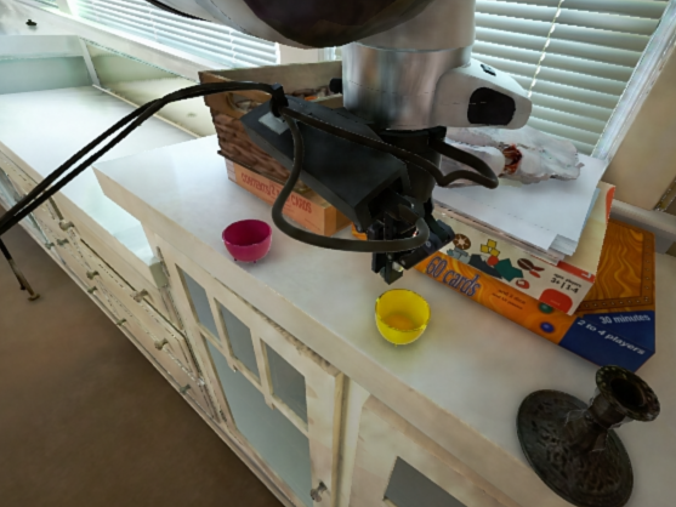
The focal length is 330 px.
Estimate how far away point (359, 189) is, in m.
0.16
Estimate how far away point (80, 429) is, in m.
1.18
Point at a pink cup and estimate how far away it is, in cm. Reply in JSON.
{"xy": [242, 238], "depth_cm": 44.2}
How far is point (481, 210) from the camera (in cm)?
36.1
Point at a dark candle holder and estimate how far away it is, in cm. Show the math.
Position in the image: (588, 437)
Edge pixels: (559, 495), (605, 365)
Size in pixels = sqrt((605 - 559)^2 + (495 - 365)^2) = 138 px
True size ≈ 10.8 cm
Depth = focal length * true size / size in pixels = 330 * 10.8 / 138 = 25.8 cm
